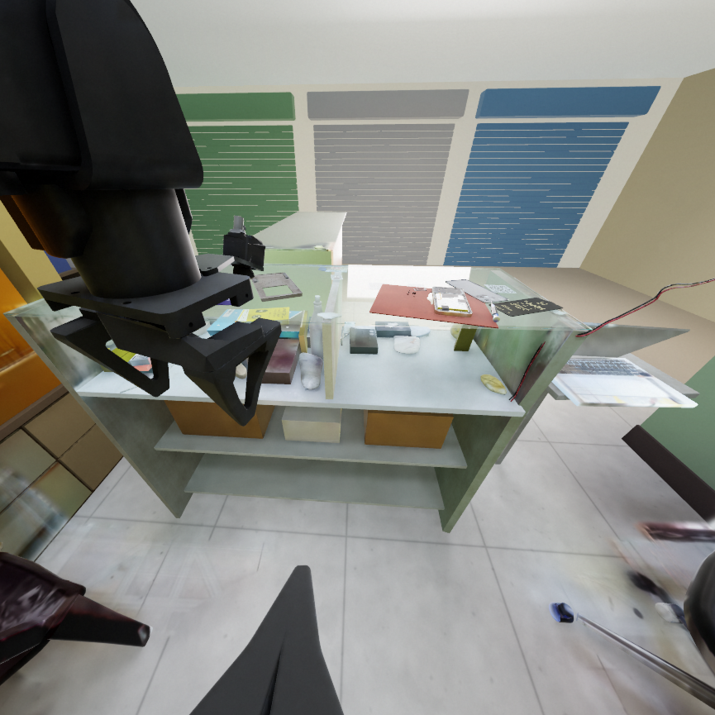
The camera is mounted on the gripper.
front-most of the grey perforated tray @ 281,278, the silver laptop @ 607,377: The grey perforated tray.
shallower of pixel 79,271 and the red mat @ 386,301: Pixel 79,271.
the silver laptop @ 607,377 to the grey perforated tray @ 281,278 dist: 1066 millimetres.
closer to camera (pixel 141,59 vs the black screen guard card @ 510,309): Pixel 141,59.
pixel 107,16 depth (from camera): 89 millimetres.
sensor-to-pixel 112,79 distance: 92 millimetres.
pixel 121,169 range from camera: 98 millimetres.
